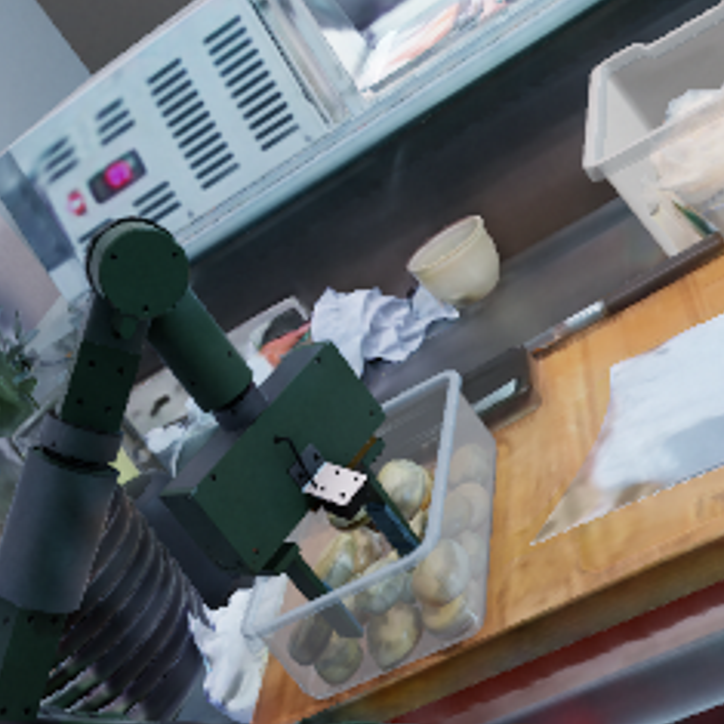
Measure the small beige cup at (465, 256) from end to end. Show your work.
Real size ≈ 9.1 cm
Edges: (430, 292), (488, 234)
Size in pixels = √((488 − 430)² + (292 − 234)²) = 82 px
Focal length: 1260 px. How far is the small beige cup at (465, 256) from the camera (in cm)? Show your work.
Depth = focal length × real size ÷ size in pixels = 1260 × 9.1 ÷ 82 = 139.8 cm
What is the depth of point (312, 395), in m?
0.845
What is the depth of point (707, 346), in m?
0.930
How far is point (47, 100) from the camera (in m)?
2.441
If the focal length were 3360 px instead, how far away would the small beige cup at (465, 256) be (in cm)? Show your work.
Depth = focal length × real size ÷ size in pixels = 3360 × 9.1 ÷ 82 = 372.9 cm
